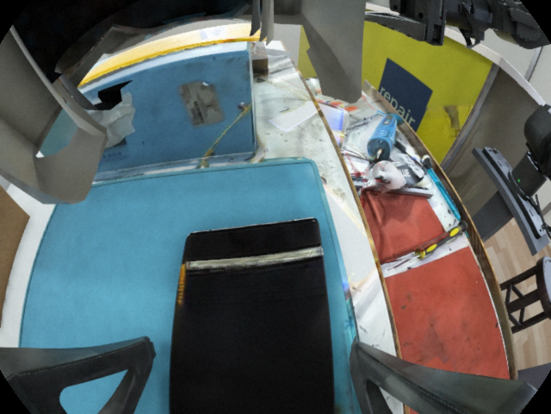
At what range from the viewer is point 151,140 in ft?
0.486

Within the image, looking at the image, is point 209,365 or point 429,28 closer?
point 209,365

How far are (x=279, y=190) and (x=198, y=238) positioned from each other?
0.214 feet

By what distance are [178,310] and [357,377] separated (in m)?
0.088

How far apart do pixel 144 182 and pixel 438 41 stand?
31.5cm

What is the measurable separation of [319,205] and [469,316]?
0.195 meters

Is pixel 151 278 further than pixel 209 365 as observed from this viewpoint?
Yes

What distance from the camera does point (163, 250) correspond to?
0.123 metres

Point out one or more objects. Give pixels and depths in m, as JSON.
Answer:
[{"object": "stool", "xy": [503, 286], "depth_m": 0.674}, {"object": "thin blue screwdriver", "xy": [427, 160], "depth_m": 0.250}, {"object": "yellow packaging bag", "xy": [225, 35], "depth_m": 0.129}]

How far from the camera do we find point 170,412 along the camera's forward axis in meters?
0.062

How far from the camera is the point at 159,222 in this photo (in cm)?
13.5

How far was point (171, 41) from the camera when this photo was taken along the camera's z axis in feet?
0.437

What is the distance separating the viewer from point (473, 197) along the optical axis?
21.24 inches

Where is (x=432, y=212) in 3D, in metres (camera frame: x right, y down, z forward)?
(0.183, 0.007, 0.212)

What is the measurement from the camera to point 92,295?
0.100 meters

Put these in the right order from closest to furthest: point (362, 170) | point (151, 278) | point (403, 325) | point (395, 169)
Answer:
point (151, 278) < point (403, 325) < point (395, 169) < point (362, 170)

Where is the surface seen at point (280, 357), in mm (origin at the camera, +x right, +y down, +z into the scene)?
(2, 67, 83)

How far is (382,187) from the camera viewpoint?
21.5cm
